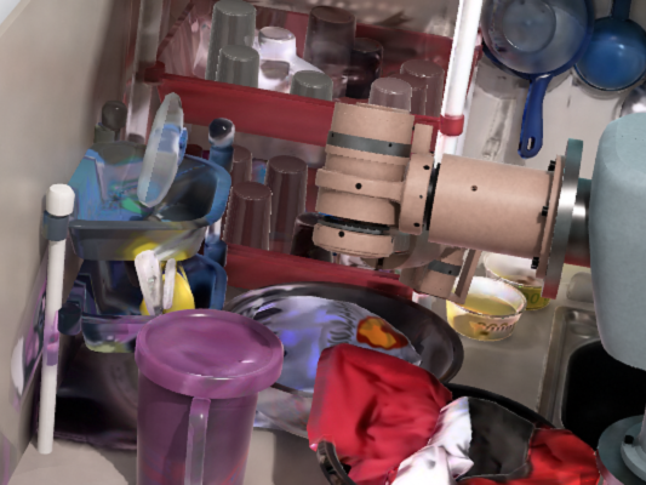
Prompt: Say which is nearer to the lens: the purple lidded jug near 166,341 or the blue kitchen utensil near 533,43.
Response: purple lidded jug

Prompt: I'm trying to figure out if the surface at 474,24 or the surface at 427,146 is closer to the camera. Which?
Response: surface at 427,146

Prompt: From the camera, how far is the surface at 291,336 in feet? Leave out the unit.
Response: 8.4

Prompt: camera to the surface at 263,346 distance pls
(in feet) Leave out the unit.
Response: 7.6

Prompt: What's the camera depth reading for the surface at 455,479 in feet? Leave out the unit.
Response: 7.5

